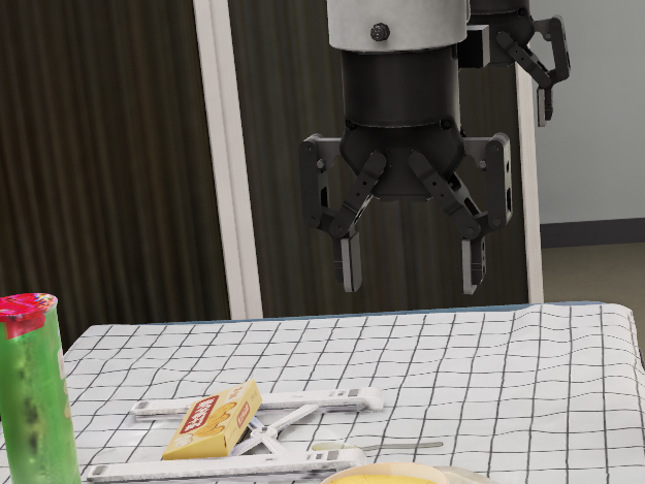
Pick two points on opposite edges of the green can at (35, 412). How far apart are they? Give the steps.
Actual size ≈ 6.5 cm
Edge pixels: (1, 418), (70, 407)
Apparent size = √((70 - 1)² + (418 - 407)²) = 70 px
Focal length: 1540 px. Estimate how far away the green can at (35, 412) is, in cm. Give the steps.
Distance from the camera = focal length · actual size / apparent size = 1540 · 6.5 / 70 = 143.0 cm
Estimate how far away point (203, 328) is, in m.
2.018
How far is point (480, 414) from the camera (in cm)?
164.7
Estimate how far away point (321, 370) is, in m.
1.823
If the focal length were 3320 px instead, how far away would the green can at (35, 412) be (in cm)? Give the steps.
Distance from the camera = focal length · actual size / apparent size = 3320 · 6.5 / 70 = 308.3 cm
